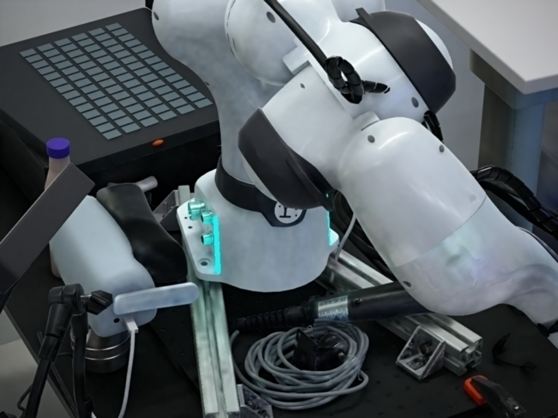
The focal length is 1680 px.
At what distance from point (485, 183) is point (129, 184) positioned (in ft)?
1.657

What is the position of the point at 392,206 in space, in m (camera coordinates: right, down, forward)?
(0.098, -0.003, 1.452)

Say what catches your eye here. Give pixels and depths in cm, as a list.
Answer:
- black cylinder [380,303]: 194.7 cm
- coiled gray cable [285,341]: 196.4 cm

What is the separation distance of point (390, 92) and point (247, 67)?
170mm

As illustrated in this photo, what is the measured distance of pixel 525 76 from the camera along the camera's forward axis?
2364 mm

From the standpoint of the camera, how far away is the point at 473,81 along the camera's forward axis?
3435mm

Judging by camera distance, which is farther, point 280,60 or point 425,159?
point 280,60

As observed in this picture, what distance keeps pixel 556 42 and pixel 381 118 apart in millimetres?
999

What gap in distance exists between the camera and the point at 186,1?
1805mm

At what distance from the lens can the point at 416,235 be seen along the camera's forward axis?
1.454m

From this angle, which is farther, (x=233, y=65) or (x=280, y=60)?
(x=233, y=65)

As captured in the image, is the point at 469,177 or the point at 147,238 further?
the point at 147,238

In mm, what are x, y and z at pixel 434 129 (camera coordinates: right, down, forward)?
(143, -73, 1547)

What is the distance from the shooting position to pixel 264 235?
1957mm

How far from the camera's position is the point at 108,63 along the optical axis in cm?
234.8

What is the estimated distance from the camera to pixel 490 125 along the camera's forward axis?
2.544 metres

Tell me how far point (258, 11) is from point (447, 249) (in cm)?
29.8

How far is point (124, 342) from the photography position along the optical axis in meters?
1.950
